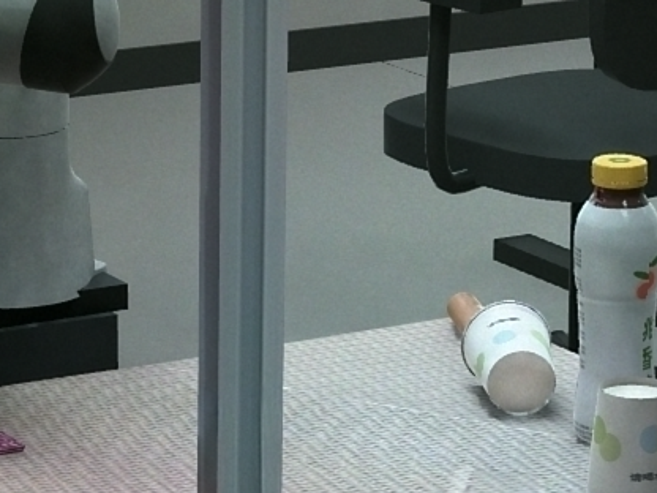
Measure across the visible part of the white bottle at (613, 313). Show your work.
True span ≈ 5.7 cm
Endpoints: (578, 313), (655, 313)
Apparent span = 655 - 578 = 77 px
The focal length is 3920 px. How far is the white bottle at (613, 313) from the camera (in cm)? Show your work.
Depth = focal length · true span / apparent span = 3920 · 5.7 / 77 = 290.2 cm
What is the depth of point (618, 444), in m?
2.775
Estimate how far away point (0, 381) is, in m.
3.229
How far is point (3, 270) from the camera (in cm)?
322.0
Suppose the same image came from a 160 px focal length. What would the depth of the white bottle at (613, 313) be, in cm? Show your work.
Depth = focal length · true span / apparent span = 160 · 5.7 / 77 = 11.8 cm
